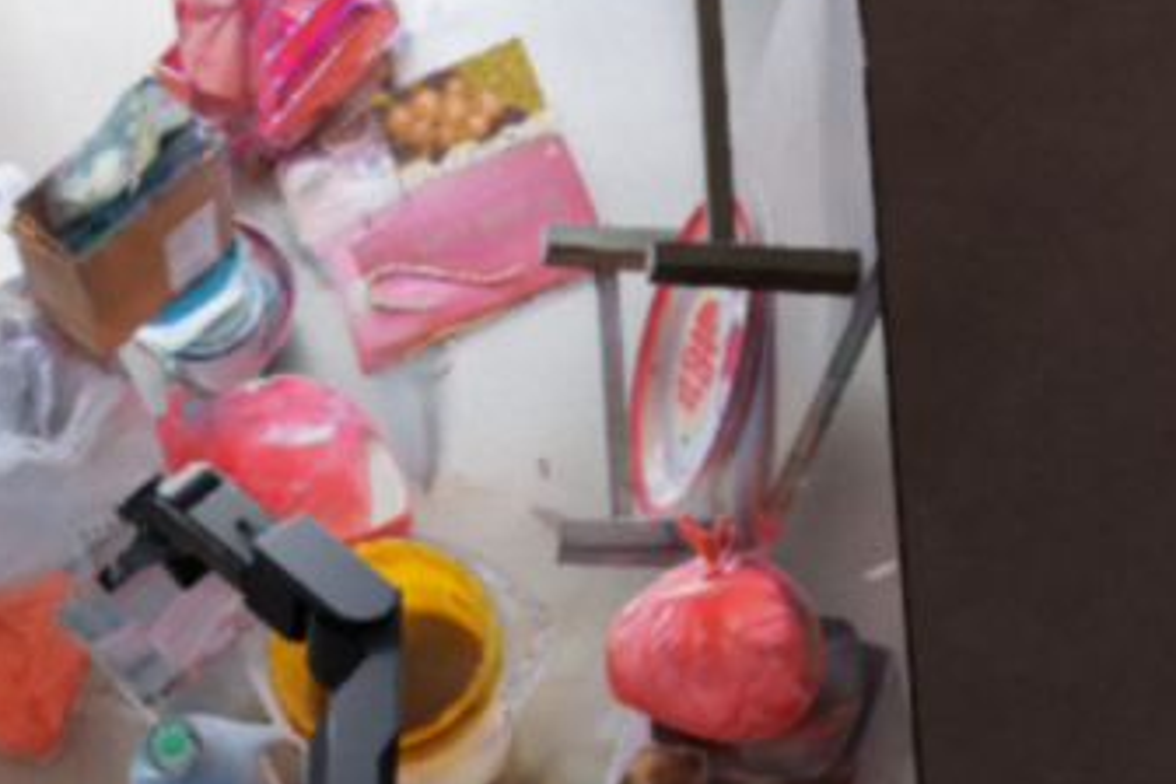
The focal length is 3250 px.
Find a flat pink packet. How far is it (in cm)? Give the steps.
Position in the image: (386, 278)
Edge pixels: (329, 258), (569, 155)
Apparent span = sqrt((569 - 329)^2 + (258 - 155)^2) = 261 px
Actual span ≈ 34.8 cm
Distance from the camera = focal length * actual span / apparent span = 3250 * 34.8 / 261 = 433.3 cm
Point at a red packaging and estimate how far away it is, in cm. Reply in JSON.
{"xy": [369, 19], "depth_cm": 441.6}
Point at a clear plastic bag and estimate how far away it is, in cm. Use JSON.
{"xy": [1, 383], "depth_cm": 396.8}
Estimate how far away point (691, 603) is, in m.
3.58
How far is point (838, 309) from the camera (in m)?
3.35
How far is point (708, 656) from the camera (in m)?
3.55
